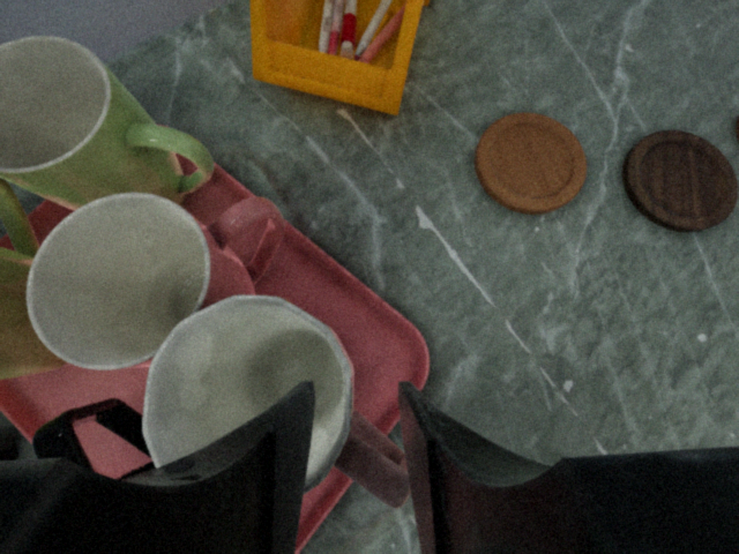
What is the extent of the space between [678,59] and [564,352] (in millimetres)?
302

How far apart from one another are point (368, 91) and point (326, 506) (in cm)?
29.6

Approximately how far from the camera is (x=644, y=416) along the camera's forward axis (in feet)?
0.797

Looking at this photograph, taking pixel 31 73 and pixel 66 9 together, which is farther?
pixel 66 9

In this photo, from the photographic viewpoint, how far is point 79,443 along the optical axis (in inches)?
5.56

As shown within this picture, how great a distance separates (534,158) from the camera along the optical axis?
0.280 metres

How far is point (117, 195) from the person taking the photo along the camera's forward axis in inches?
6.33

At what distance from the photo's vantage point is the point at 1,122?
195 millimetres

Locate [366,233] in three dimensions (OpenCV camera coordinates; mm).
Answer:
(-2, -35, 271)

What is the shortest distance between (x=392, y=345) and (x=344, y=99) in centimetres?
19.5

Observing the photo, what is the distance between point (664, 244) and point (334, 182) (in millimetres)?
274

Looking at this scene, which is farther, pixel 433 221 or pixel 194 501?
pixel 433 221

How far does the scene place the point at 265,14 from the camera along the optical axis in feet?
0.794

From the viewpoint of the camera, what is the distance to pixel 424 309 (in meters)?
0.258

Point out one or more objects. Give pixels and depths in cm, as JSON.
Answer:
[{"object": "white pen", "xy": [370, 31], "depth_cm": 30.2}, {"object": "dark brown wooden coaster", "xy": [704, 196], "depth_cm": 27.5}, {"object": "pink cup", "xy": [106, 312], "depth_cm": 19.1}]

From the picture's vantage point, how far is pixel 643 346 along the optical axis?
0.254 meters

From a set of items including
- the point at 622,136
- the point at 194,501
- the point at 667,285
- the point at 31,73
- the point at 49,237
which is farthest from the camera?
the point at 622,136

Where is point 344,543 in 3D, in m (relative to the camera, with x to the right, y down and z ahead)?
(-0.016, 0.177, 0.223)
